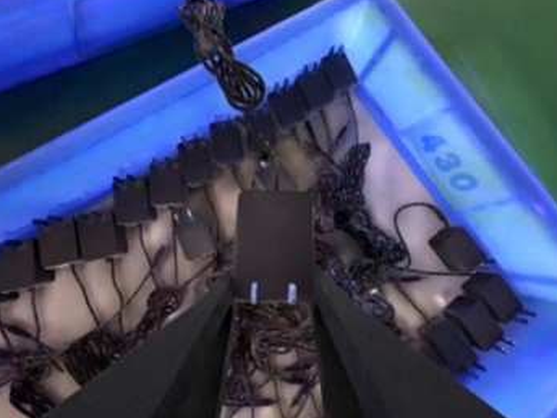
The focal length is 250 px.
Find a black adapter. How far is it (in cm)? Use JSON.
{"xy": [504, 303], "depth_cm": 27.4}
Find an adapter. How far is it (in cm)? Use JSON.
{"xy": [287, 238], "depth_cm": 10.2}
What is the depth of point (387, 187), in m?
0.31
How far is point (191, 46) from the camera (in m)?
0.32
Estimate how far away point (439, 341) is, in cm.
25.9
